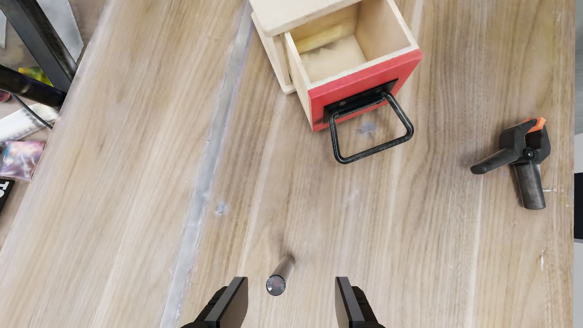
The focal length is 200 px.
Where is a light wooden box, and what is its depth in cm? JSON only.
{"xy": [343, 51], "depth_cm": 28.9}
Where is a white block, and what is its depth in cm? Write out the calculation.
Location: (4, 126)
Edges: (8, 115), (19, 139)
Span in pixels = sqrt((19 - 8)**2 + (139 - 115)**2) = 26 px
Real span ~ 5.7 cm
Distance from the camera = focal length * real span / span in pixels = 200 * 5.7 / 26 = 43.8 cm
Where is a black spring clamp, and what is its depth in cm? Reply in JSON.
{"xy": [521, 142], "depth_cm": 24.0}
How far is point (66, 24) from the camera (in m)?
0.49
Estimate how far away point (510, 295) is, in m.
0.24
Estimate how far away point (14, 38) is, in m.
0.50
